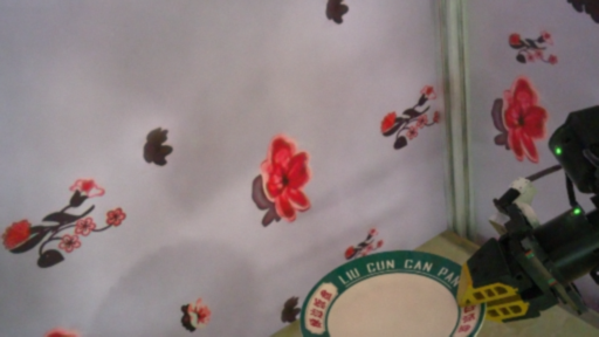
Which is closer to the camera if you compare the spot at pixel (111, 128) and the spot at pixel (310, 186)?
The spot at pixel (111, 128)
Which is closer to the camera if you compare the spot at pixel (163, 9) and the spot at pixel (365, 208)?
The spot at pixel (163, 9)
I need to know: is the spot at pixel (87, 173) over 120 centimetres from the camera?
No
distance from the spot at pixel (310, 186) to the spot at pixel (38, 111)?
About 35 centimetres
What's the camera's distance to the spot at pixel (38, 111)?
About 58 centimetres
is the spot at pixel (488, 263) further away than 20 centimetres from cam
Yes
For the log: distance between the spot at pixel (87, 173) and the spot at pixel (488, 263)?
About 41 centimetres
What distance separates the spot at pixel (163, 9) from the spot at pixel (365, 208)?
About 40 centimetres
